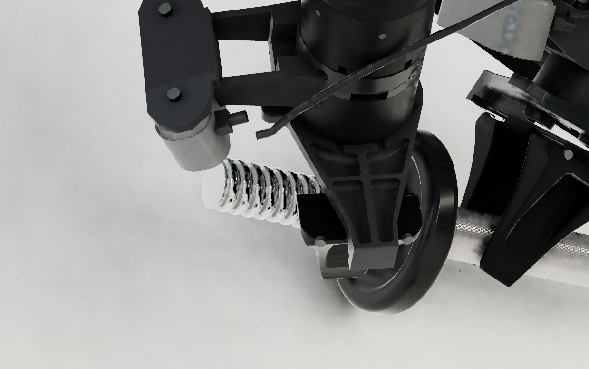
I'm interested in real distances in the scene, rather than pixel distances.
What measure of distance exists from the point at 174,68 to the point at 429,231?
0.558 feet

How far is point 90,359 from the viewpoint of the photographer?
3.108 feet

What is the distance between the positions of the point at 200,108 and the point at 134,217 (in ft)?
0.498

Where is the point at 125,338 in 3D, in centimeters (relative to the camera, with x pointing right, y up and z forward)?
(-8.0, -7.2, 96.4)

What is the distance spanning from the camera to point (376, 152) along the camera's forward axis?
91.5cm

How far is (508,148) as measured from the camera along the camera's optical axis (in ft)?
3.487

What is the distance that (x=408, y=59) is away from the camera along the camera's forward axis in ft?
2.859

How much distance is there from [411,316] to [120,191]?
0.169 meters

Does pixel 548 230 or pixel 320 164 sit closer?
pixel 320 164

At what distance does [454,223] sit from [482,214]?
59mm

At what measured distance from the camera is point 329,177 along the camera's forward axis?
90.4 centimetres

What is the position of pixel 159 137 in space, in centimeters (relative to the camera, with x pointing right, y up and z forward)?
(-6.9, 2.4, 104.4)

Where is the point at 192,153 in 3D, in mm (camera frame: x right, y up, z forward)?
(-44, 14, 884)

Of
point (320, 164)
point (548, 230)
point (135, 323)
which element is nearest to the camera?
point (320, 164)

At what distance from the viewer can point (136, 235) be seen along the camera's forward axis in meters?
1.002

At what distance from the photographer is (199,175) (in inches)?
41.12

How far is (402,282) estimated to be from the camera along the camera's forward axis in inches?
39.08

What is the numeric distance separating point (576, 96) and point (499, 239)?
0.082 metres

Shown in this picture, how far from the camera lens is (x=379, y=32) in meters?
0.846

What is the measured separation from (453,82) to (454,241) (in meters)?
0.178

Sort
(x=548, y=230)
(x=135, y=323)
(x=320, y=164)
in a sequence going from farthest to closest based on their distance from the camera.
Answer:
(x=548, y=230), (x=135, y=323), (x=320, y=164)

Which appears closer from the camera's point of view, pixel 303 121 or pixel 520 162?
pixel 303 121
